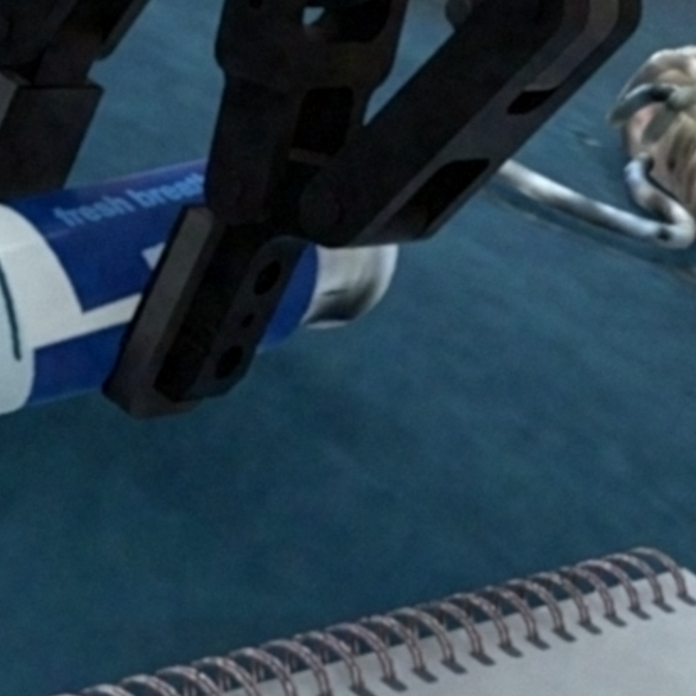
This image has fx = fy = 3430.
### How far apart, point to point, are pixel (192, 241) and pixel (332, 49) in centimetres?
3.8

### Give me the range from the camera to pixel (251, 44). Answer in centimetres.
53.1

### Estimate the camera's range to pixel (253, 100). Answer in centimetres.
53.7

